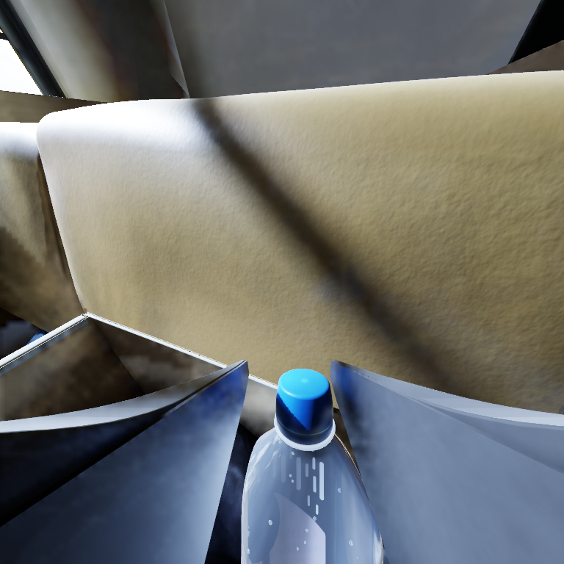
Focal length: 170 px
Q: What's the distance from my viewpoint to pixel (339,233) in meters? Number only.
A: 0.119
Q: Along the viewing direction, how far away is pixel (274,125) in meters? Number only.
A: 0.123
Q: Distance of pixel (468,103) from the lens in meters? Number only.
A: 0.094
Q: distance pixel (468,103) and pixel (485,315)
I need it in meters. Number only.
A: 0.120
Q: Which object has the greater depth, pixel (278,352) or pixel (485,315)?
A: pixel (278,352)
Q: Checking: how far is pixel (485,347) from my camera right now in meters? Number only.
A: 0.110
